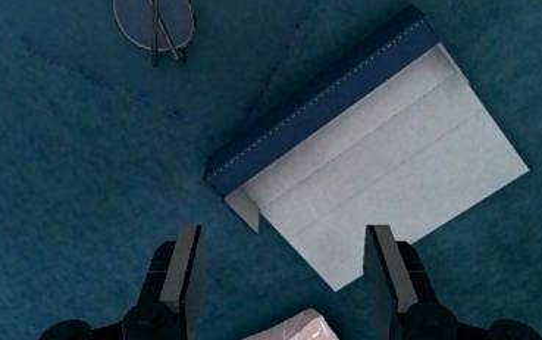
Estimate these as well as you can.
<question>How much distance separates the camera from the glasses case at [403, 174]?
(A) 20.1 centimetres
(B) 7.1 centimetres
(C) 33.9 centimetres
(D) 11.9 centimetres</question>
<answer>C</answer>
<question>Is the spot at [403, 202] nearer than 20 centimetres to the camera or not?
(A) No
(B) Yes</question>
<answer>A</answer>
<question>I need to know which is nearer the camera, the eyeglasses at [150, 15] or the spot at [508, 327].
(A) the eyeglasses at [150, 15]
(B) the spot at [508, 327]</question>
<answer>B</answer>
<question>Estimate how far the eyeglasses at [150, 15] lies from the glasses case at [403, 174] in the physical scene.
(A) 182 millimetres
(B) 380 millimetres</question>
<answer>A</answer>
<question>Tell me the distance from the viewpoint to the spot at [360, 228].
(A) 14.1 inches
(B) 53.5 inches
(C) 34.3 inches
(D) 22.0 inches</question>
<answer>A</answer>
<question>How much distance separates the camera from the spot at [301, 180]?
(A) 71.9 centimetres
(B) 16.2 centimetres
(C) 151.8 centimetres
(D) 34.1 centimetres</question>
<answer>D</answer>
